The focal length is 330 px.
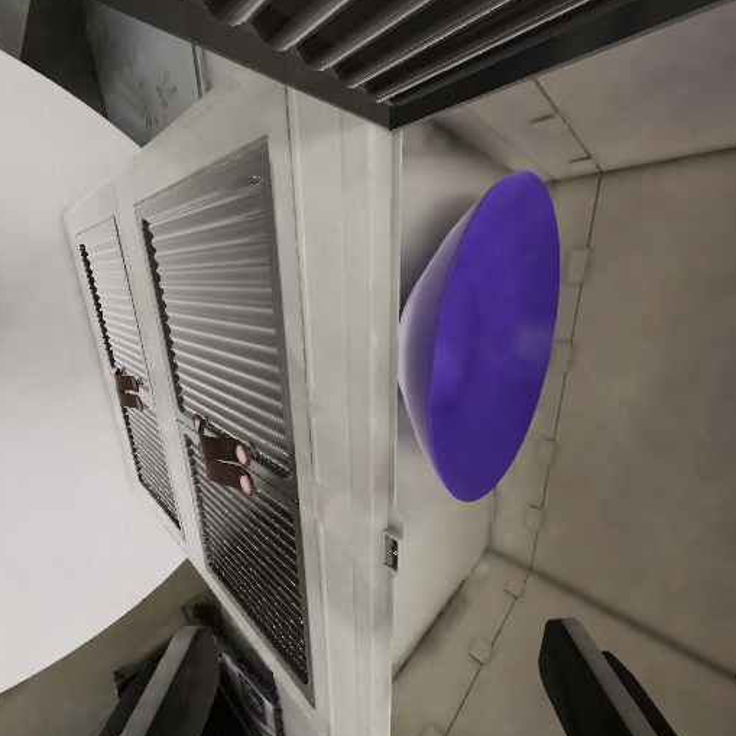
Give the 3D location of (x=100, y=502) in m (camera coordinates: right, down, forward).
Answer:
(-0.461, 0.235, 0.552)

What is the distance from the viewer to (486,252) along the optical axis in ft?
0.787

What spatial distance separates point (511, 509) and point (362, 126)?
1.443 ft

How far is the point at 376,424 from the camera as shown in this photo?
14.6 cm

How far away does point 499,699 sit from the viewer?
10.99 inches

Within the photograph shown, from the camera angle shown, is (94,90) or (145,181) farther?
(94,90)

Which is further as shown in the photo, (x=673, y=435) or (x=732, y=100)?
(x=673, y=435)

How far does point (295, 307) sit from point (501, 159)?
0.219 m

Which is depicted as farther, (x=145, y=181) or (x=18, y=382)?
(x=18, y=382)

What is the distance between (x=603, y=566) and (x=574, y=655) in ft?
1.268

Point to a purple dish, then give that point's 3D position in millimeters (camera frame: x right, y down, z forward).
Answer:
(505, 333), at (118, -28, 286)

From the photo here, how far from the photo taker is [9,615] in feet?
1.585

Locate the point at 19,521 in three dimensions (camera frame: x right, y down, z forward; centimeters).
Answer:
(-52.4, 23.3, 47.9)

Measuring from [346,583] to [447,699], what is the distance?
214 mm

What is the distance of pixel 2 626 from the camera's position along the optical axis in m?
0.479

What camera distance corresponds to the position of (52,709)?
1147 mm

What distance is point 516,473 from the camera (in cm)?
40.1

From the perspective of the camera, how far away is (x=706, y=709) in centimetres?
27.2
